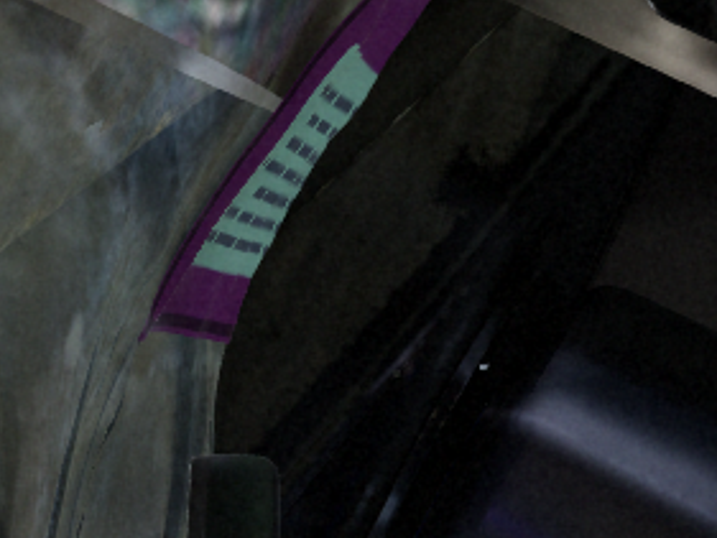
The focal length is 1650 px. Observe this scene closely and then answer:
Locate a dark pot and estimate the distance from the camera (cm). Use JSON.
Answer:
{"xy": [641, 427], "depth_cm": 44.8}

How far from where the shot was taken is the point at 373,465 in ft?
1.34

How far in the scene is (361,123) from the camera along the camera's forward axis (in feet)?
1.34

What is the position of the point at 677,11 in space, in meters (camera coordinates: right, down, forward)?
(0.054, -0.044, 0.284)

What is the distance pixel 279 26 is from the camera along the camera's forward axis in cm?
13.1

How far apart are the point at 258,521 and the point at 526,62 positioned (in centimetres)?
33.1

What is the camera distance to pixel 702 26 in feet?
0.93

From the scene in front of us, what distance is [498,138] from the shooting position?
1.356 feet

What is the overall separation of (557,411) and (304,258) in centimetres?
12.4

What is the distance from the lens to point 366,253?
358 mm

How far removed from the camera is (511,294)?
1.528 feet

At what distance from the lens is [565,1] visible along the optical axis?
11.45 inches

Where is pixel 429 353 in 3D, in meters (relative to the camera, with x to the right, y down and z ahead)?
(0.017, 0.020, 0.406)

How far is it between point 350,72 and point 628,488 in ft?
0.98
